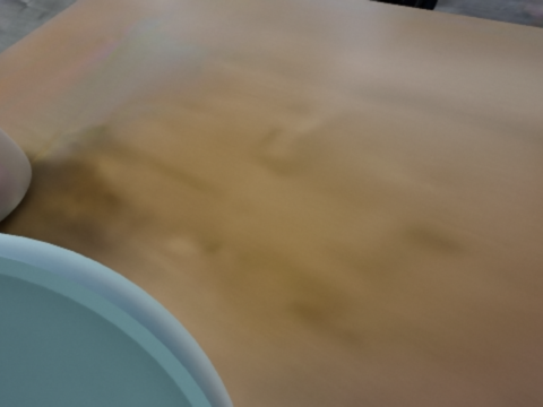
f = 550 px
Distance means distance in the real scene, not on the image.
Q1. Calculate the distance from point (x=332, y=157) to point (x=235, y=354).
A1. 19.0 cm

Q2. Could you estimate how far point (x=46, y=234) is from the camera?
A2. 48.3 cm

Q3. Point (x=108, y=341) and point (x=332, y=157): which is further from the camera?
A3. point (x=332, y=157)

Q4. Along the viewing direction, how far away is point (x=248, y=242)?
A4. 42.8 cm

Q5. What is the depth value of point (x=235, y=354)?
A5. 36.6 cm

Q6. Tell me the distance from the viewpoint to point (x=253, y=339).
A6. 37.1 cm

